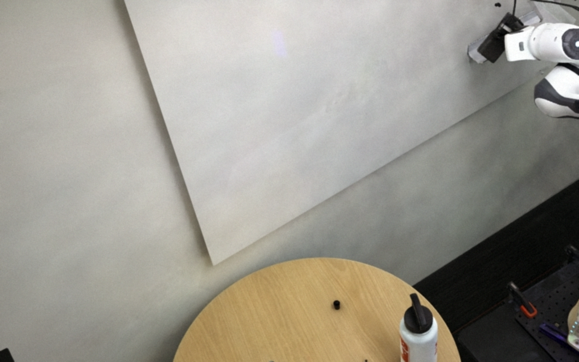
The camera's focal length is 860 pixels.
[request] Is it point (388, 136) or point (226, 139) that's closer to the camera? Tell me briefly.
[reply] Point (226, 139) is closest.
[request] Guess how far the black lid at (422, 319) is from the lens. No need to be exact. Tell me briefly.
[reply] Maybe 2.0 m.
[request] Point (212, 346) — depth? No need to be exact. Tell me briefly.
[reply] It's 2.3 m away.
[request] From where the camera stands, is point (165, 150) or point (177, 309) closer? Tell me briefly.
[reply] The nearer one is point (165, 150).
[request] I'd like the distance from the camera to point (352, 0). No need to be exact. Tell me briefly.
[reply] Roughly 2.0 m from the viewpoint.
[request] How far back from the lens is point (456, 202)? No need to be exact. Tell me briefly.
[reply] It's roughly 3.0 m from the lens.
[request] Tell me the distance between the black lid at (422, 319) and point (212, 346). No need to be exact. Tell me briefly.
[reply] They're about 0.6 m apart.
